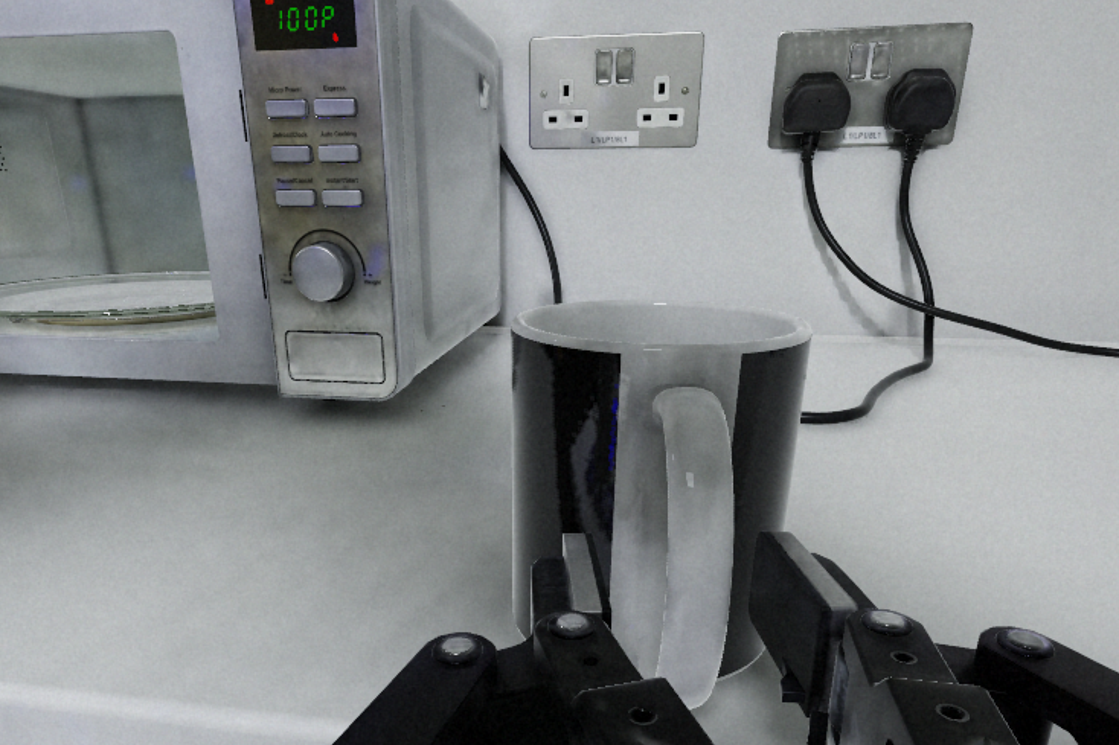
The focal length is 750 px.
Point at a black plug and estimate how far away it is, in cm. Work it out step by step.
Position in the image: (827, 96)
Endpoints: (789, 91), (833, 131)
Size in the image = √((833 - 789)² + (131 - 91)²) = 59 px
True size ≈ 4.8 cm
Depth = focal length · true size / size in the image = 750 · 4.8 / 59 = 61.0 cm
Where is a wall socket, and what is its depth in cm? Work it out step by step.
Position in the image: (616, 124)
Endpoints: (529, 90), (701, 90)
Size in the image = 701 - 529 = 172 px
True size ≈ 14.6 cm
Depth = focal length · true size / size in the image = 750 · 14.6 / 172 = 63.7 cm
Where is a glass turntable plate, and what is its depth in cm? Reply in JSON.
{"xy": [70, 303], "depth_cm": 56.9}
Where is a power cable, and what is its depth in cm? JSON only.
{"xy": [923, 366], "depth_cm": 55.7}
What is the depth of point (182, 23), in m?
0.42
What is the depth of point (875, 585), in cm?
26.1
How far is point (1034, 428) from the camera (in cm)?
43.1
